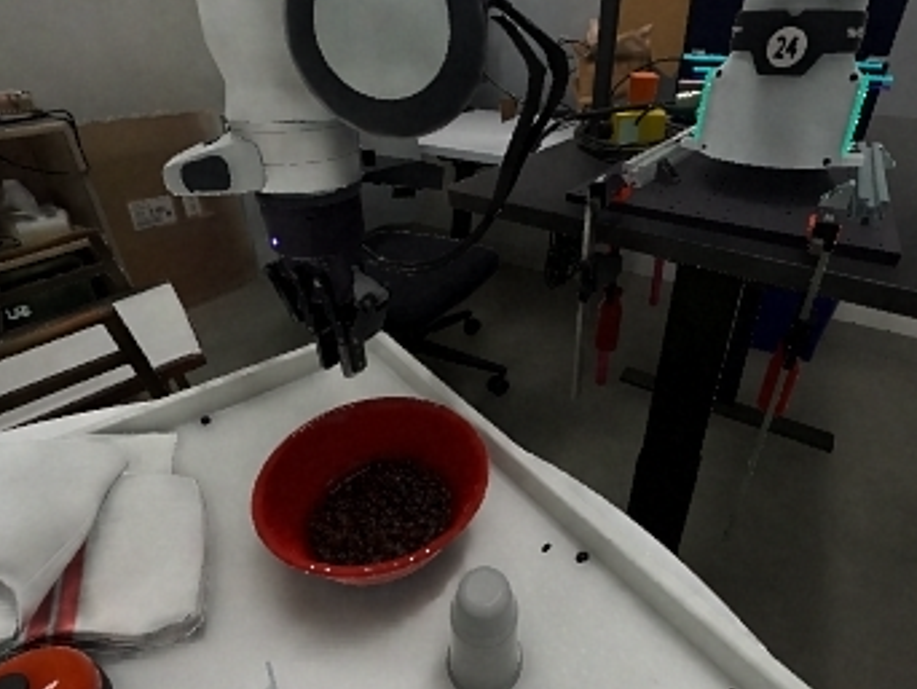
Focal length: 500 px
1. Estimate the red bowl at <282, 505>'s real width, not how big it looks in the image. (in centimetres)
15.9 cm
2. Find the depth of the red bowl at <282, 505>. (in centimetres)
36.0 cm
